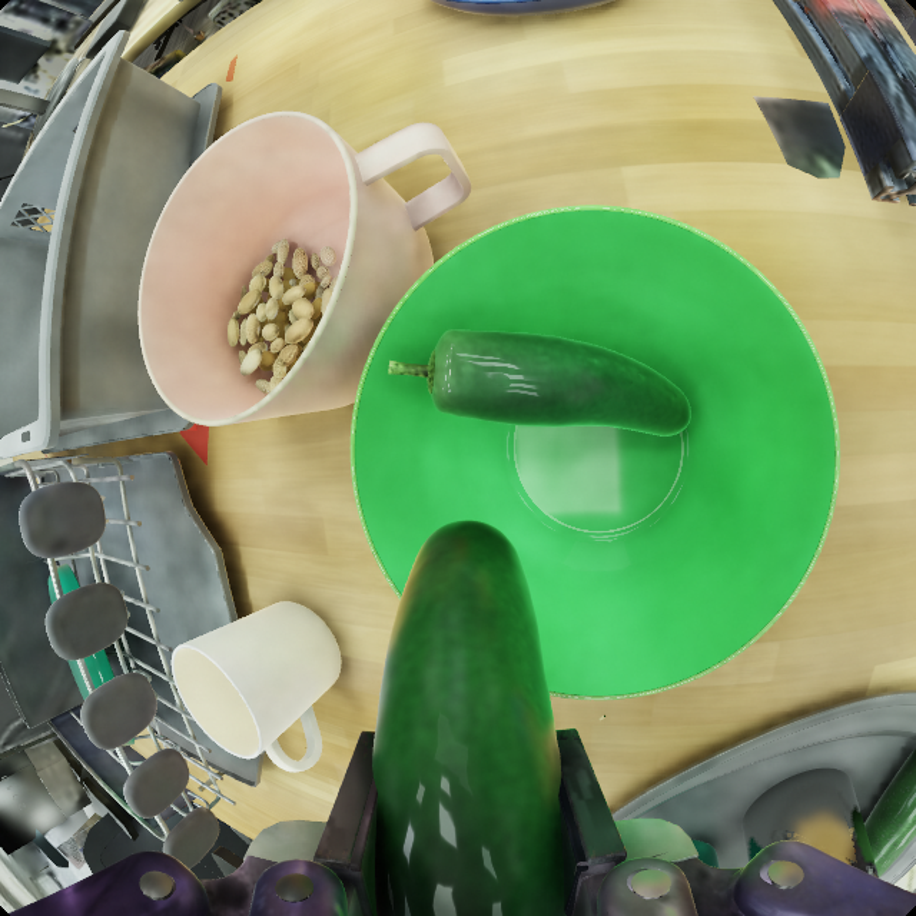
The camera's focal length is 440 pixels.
sideways move needed to align with the white mug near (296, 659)? Answer in a sentence. -> It comes to 8.8cm left.
Relative to my gripper, is the dish rack near (130, 564) on the left or the right? Tell me briefly. -> The dish rack near (130, 564)? left.
Along the gripper's forward direction, how far do the fingertips have left to the dish rack near (130, 564)? Tell me briefly. -> Looks like 16.2cm.
In the direction the gripper is pointing, how far off is the white mug? Tell me briefly. -> Approximately 13.0cm.
